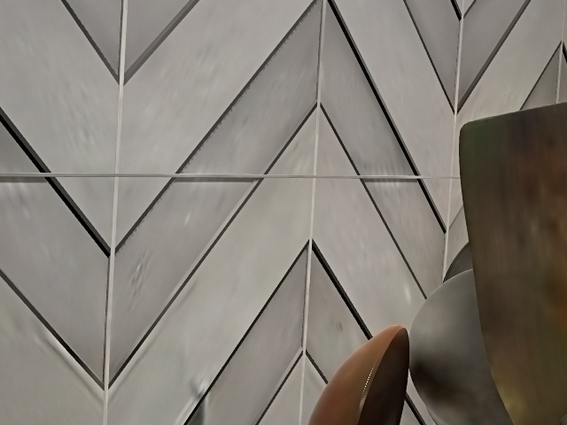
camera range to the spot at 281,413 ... 619 mm.
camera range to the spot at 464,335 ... 326 mm.
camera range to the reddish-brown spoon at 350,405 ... 283 mm.
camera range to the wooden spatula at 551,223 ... 282 mm.
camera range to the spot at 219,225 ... 568 mm.
